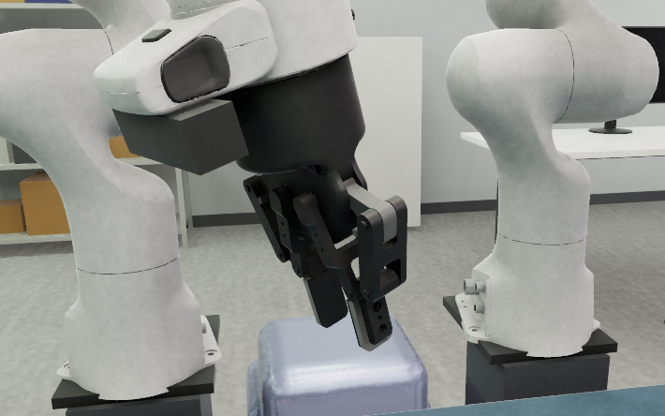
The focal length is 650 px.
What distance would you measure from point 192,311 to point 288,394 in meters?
0.149

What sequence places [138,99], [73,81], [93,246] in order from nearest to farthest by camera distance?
[138,99] → [73,81] → [93,246]

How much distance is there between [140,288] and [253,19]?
0.480 metres

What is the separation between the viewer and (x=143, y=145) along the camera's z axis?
0.335m

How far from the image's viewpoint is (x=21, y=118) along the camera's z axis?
0.639m

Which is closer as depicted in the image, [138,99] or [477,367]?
[138,99]

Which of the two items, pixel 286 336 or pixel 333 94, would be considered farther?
pixel 286 336

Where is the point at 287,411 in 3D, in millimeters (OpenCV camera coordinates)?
(-53, 242, 768)

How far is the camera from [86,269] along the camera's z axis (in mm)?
710

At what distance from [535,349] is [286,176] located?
20.70 inches

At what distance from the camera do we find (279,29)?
30.3 cm

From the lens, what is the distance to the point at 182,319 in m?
0.749

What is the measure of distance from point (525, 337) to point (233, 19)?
2.020ft

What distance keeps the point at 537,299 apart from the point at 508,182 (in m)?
0.148

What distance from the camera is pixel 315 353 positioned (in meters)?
0.824

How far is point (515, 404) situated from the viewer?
0.685m

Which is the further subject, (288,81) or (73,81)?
(73,81)

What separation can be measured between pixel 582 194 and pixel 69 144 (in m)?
0.562

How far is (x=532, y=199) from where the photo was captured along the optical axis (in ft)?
2.477

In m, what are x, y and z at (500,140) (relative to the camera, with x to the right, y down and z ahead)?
(0.196, -0.079, 0.749)

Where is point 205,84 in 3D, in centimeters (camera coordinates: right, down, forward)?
(-5.6, -5.4, 29.6)

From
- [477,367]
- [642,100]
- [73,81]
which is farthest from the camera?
[477,367]

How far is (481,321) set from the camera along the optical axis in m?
0.861
